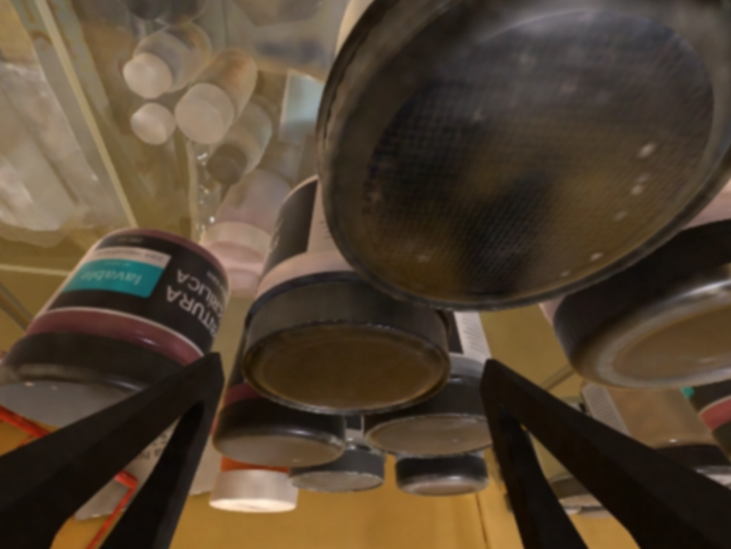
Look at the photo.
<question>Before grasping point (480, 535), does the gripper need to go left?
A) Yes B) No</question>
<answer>B</answer>
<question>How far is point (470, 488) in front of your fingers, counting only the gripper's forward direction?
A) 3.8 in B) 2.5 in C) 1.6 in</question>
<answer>B</answer>
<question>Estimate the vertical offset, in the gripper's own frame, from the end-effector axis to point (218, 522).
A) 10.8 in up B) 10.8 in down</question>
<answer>B</answer>
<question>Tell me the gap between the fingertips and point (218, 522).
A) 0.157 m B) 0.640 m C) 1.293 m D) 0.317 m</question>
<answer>D</answer>
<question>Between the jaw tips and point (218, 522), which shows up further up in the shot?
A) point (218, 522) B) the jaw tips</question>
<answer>B</answer>
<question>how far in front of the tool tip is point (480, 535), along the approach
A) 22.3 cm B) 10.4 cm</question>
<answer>B</answer>
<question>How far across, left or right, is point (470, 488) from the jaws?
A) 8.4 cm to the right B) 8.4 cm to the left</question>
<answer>A</answer>
